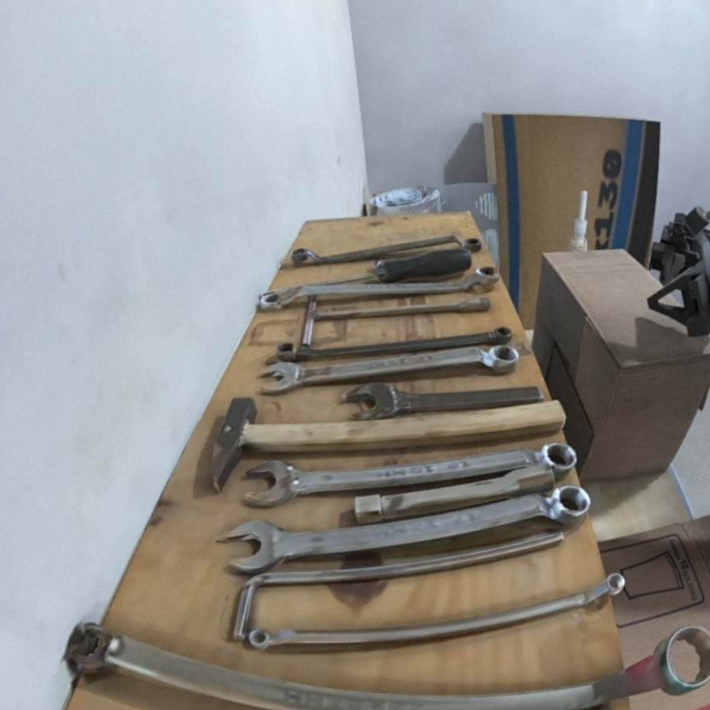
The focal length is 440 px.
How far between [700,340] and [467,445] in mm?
384

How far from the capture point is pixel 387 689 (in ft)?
0.606

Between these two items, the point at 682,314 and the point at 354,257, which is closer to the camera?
the point at 682,314

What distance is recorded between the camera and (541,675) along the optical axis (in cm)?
17.7

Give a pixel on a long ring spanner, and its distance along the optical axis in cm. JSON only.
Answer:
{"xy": [418, 706], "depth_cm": 16.1}

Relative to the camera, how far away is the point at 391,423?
32.7cm

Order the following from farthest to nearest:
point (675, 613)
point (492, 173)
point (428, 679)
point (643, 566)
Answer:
point (492, 173) → point (643, 566) → point (675, 613) → point (428, 679)

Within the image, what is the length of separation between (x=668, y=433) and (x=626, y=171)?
66.93 inches

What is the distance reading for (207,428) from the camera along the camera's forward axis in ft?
1.172

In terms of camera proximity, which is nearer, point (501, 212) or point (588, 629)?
point (588, 629)

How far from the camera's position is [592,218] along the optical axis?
1.807 metres

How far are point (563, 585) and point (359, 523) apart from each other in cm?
13.4

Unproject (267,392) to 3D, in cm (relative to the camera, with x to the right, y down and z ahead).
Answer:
(-7.8, 3.4, 38.9)

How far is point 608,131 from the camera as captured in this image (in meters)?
1.576

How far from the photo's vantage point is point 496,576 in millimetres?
232

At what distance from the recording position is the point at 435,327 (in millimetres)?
452

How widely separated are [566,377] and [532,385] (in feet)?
1.018

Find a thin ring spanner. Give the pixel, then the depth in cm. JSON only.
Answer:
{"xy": [525, 613], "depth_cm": 20.4}

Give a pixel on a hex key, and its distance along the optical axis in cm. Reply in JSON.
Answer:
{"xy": [367, 573], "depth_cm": 23.9}

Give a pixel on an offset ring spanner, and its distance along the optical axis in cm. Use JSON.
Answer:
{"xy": [305, 255], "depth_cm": 59.5}

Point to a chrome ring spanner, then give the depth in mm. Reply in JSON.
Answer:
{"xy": [490, 276], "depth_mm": 490}

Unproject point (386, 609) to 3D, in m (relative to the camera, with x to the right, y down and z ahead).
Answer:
(0.019, 0.145, 0.225)
